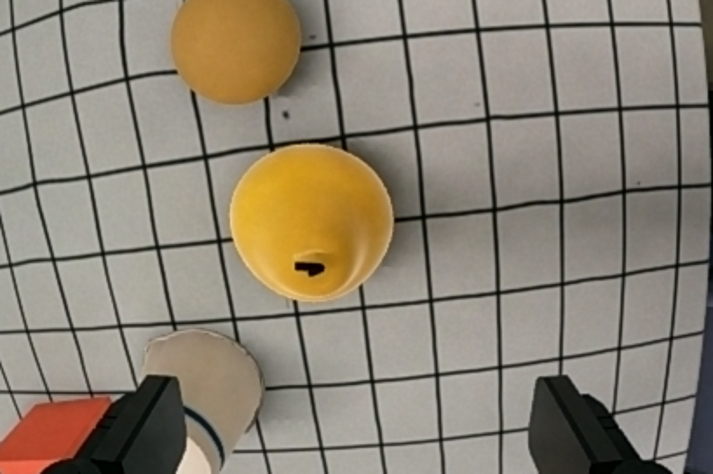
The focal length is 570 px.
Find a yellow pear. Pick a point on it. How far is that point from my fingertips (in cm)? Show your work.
Where the fingertips would meet: at (357, 401), depth ~ 13.6 cm
Yellow pear: at (337, 239), depth ~ 21.8 cm
Forward = object depth - fingertip depth = 21.8 - 13.6 = 8.2 cm
Right of the fingertips ~ -0.8 cm
Down from the fingertips ~ -3.8 cm
Total distance = sqrt(forward**2 + right**2 + down**2) = sqrt(8.2**2 + (-0.8)**2 + (-3.8)**2) = 9.1 cm
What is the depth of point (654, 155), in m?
0.28
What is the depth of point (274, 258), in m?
0.22
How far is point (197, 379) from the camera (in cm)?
27.7
